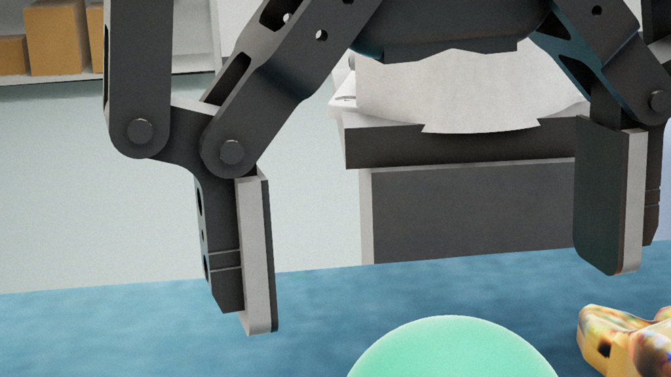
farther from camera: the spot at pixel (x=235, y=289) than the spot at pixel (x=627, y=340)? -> No.
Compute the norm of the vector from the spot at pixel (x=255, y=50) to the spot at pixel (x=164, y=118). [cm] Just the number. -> 2.5
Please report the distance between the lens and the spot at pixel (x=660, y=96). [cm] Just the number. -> 22.2
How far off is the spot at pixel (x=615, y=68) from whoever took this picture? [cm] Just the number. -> 21.9
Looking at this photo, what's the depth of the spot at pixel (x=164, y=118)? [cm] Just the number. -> 19.3
